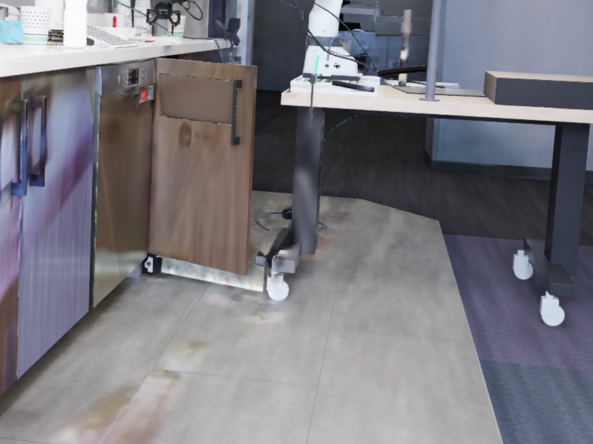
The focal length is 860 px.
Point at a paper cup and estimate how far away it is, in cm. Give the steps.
Position in the image: (38, 17)
Opposite edges: (34, 47), (36, 6)
Size in pixels = sqrt((36 - 34)**2 + (47 - 6)**2) = 41 px
True size ~ 11.3 cm
Depth = focal length * true size / size in pixels = 860 * 11.3 / 41 = 237.0 cm
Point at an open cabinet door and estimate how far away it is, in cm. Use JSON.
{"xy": [185, 234], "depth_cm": 305.2}
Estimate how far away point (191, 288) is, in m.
3.093
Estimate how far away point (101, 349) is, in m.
2.489
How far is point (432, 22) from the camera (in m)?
2.812
